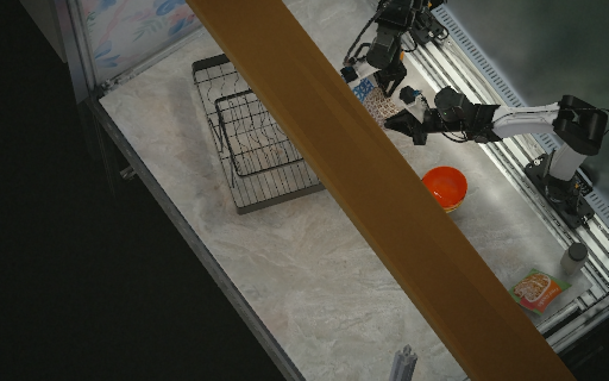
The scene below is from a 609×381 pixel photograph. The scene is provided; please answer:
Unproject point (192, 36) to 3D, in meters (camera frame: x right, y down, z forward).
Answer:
(-0.287, -0.393, 4.289)

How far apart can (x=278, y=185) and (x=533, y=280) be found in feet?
2.172

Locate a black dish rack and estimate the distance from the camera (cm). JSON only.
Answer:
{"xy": [293, 194], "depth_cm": 406.0}

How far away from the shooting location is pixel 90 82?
4.195 m

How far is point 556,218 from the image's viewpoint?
410.8 cm

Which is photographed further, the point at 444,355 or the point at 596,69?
the point at 596,69

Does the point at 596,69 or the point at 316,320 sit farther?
the point at 596,69

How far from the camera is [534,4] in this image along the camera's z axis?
4.328 m

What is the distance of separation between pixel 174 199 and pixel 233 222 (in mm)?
158

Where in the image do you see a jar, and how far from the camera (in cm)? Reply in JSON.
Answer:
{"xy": [570, 266], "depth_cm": 400.6}

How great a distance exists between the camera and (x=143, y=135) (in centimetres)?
417.2

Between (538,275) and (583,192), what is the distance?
0.899 feet

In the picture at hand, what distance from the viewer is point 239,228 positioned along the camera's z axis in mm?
4083

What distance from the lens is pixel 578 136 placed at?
371.8cm

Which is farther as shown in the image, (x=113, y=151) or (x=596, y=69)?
(x=113, y=151)

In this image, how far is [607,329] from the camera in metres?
4.512

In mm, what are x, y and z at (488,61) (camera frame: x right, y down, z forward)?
(466, -327, 4263)

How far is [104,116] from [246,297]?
630 millimetres

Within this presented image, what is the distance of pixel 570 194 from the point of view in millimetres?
4071
